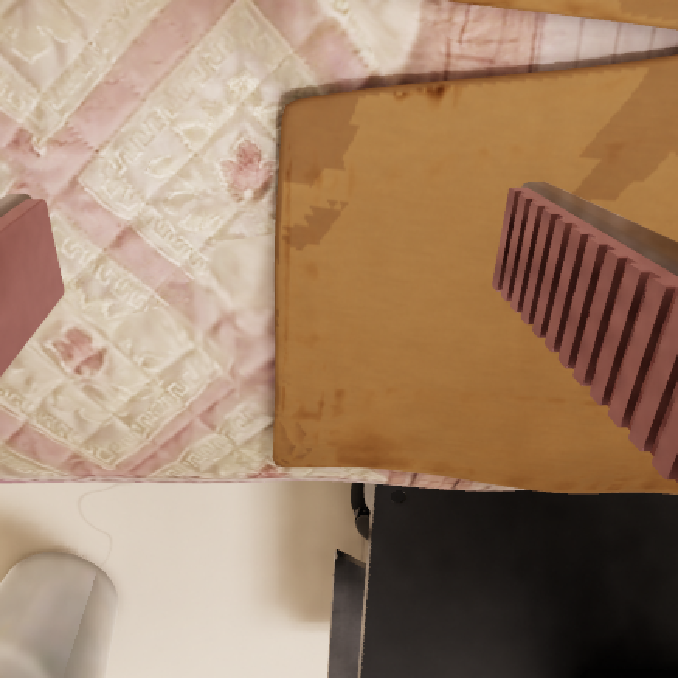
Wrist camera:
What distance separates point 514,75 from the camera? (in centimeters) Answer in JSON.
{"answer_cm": 20.0}

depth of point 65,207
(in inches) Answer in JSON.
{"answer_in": 8.1}

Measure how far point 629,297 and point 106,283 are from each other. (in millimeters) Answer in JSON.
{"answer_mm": 214}

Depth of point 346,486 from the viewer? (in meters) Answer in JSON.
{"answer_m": 0.846}

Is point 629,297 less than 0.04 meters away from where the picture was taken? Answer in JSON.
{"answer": false}

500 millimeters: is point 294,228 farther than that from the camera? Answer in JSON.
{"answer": false}

